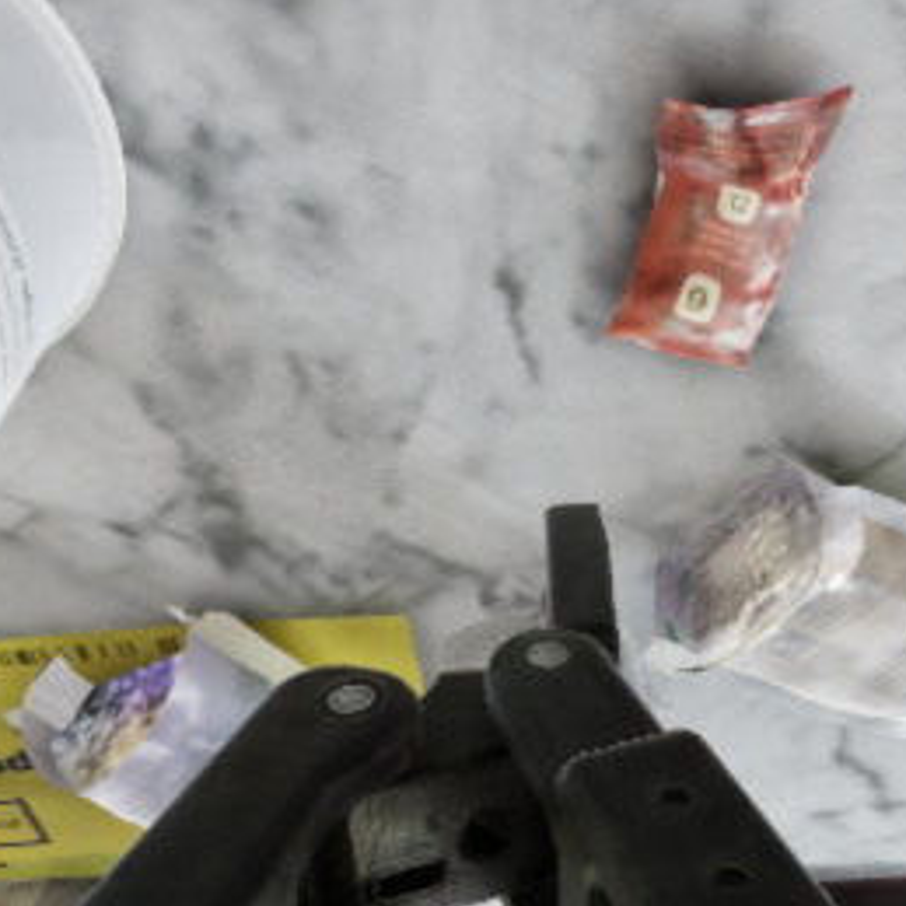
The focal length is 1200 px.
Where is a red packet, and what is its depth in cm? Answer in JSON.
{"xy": [722, 201], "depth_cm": 21.4}
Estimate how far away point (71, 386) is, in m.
0.245
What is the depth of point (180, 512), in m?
0.270
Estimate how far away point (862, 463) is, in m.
0.275
